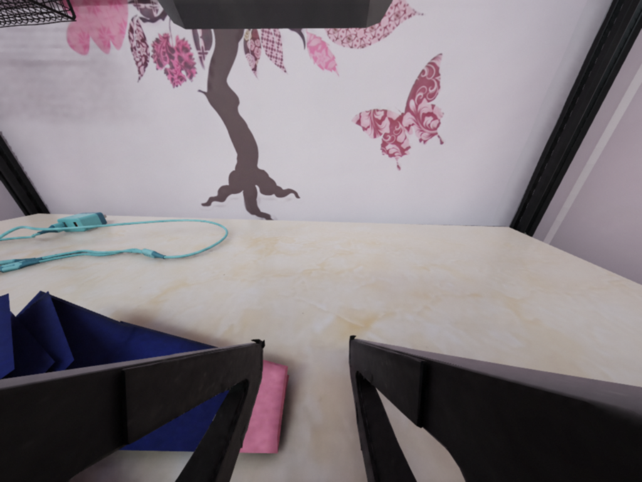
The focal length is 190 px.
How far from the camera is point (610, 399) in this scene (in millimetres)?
12

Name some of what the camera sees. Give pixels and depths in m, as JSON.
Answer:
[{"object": "black wire basket", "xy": [51, 9], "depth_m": 0.278}, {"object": "teal charging cable", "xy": [9, 265], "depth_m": 0.239}]

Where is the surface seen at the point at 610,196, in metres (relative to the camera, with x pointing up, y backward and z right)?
(0.067, -0.285, 0.441)

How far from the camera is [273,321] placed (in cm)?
16.5

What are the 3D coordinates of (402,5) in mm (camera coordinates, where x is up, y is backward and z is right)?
(386, -308, 134)

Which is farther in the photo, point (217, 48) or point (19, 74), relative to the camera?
point (19, 74)

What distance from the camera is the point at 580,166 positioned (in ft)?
1.058

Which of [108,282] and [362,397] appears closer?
[362,397]

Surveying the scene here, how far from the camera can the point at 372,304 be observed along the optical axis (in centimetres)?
18.3

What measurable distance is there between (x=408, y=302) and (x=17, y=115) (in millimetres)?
883

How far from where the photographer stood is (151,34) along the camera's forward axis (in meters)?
0.350

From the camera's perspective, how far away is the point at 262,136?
1.343ft

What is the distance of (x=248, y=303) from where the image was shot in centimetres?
18.6

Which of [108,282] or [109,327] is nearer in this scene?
[109,327]

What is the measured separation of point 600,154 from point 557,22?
0.224 meters

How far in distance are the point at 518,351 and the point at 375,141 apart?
1.283 ft

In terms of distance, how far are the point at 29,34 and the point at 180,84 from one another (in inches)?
11.50

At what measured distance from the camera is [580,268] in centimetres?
23.9
